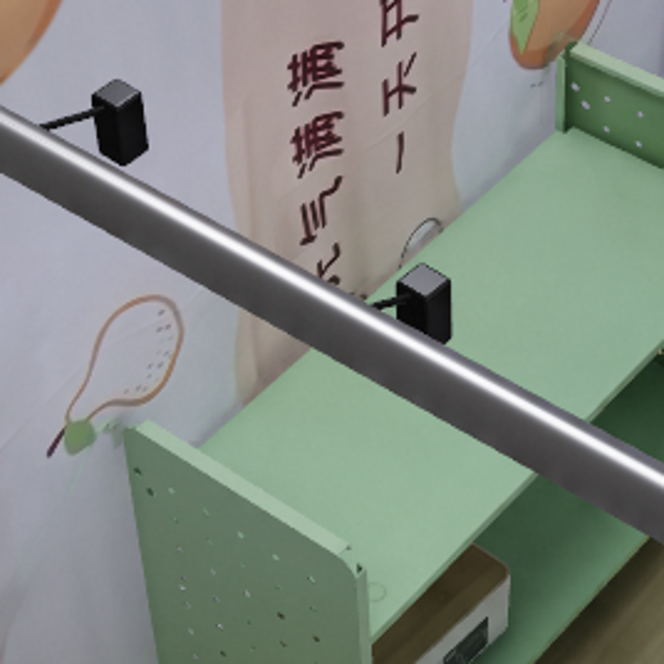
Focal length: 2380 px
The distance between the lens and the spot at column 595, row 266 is 176 cm.
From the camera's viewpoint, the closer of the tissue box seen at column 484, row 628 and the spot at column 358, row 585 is the spot at column 358, row 585.
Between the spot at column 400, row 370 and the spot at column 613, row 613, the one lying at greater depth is the spot at column 613, row 613.
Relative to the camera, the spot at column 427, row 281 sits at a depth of 76 cm.
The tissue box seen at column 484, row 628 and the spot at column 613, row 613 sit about 17 cm from each other.
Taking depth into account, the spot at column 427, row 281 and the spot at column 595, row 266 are 101 cm apart.
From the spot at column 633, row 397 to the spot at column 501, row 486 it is 37 cm.
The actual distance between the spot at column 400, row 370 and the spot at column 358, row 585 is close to 79 cm.
